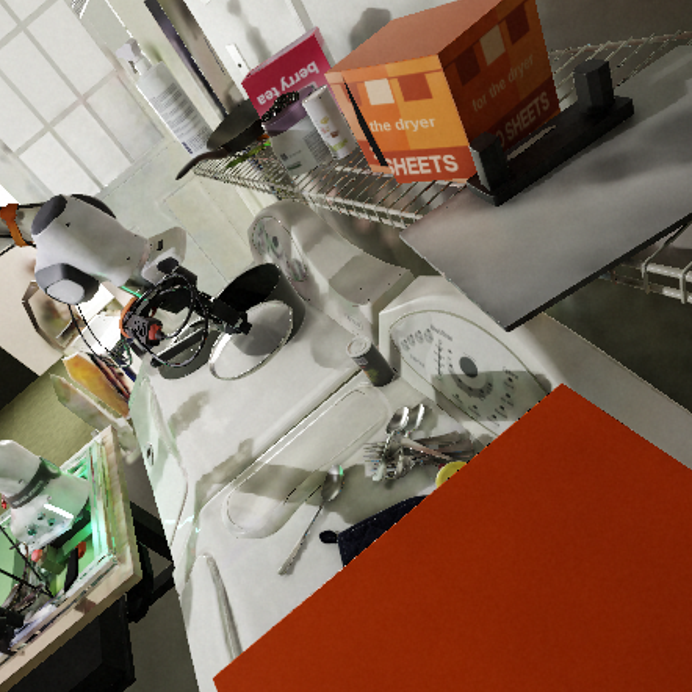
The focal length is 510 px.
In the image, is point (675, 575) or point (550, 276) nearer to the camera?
point (675, 575)

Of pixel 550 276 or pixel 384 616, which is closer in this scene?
pixel 384 616

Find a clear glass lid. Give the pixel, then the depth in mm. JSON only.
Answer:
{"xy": [235, 353], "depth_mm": 883}

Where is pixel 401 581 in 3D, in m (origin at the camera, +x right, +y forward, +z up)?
(0.033, 0.295, -0.141)

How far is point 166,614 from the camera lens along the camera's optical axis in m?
1.872

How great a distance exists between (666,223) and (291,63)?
703 millimetres

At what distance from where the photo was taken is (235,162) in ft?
3.446

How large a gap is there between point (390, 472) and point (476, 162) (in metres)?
0.431

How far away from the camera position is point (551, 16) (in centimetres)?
67.8

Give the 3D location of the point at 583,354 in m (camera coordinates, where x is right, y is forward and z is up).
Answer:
(0.251, 0.565, -0.012)

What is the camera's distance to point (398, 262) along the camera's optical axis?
159.9 cm

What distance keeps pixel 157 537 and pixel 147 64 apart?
3.822 ft

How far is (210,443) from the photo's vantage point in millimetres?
986

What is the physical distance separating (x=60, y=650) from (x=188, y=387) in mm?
880

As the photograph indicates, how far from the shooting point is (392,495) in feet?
2.315

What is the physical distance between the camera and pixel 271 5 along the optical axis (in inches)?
44.95

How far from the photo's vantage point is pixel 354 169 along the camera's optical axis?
2.396 ft

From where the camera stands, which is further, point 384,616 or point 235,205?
point 235,205
